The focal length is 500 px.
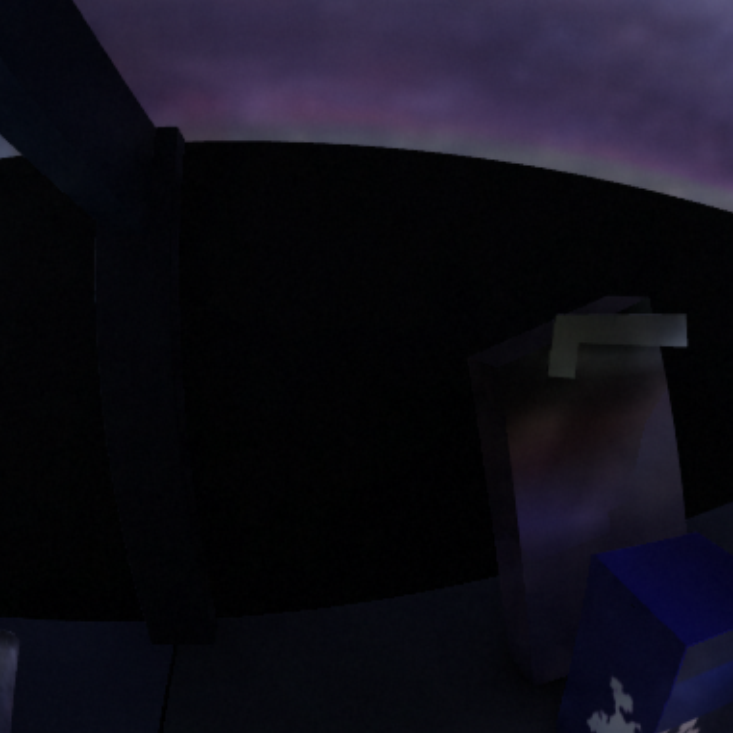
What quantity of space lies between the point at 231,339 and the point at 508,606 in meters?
0.198

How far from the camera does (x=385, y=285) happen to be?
0.272 m

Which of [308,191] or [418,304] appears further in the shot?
[418,304]

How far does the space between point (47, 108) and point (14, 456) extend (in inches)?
8.51

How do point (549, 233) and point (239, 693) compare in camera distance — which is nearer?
point (239, 693)

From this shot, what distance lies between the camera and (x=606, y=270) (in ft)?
1.006

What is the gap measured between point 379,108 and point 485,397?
134 millimetres

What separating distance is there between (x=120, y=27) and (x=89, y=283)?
15.1cm

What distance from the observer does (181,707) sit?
196 millimetres

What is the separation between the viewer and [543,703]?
0.635ft

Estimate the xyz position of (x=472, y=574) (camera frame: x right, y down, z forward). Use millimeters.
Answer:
(70, 143, 314)

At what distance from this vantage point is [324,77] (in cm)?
16.7

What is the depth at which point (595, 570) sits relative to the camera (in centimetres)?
15.6

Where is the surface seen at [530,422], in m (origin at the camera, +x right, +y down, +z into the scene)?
(0.063, 0.022, 0.182)

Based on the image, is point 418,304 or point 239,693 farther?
point 418,304

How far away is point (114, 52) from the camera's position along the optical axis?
0.421ft

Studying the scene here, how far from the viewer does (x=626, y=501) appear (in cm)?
19.9

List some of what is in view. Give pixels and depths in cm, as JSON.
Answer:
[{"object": "dark display", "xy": [591, 424], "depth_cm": 18.8}]
